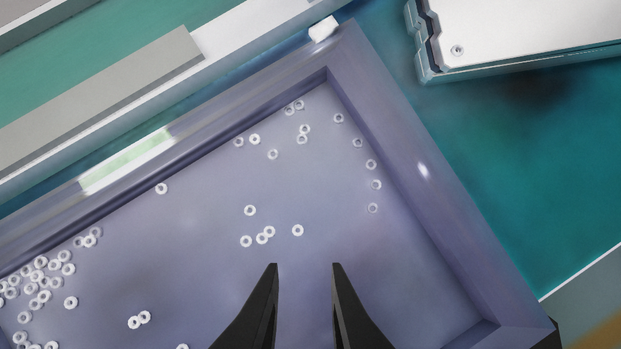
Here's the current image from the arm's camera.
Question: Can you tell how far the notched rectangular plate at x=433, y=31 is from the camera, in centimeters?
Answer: approx. 16.7 cm

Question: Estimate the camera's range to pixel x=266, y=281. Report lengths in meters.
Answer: approx. 0.109 m

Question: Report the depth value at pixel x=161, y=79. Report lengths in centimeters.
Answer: approx. 16.5 cm

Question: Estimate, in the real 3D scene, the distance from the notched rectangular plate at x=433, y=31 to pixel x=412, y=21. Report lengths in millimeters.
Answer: approx. 19 mm

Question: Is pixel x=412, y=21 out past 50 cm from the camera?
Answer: no

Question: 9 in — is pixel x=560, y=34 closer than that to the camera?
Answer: yes

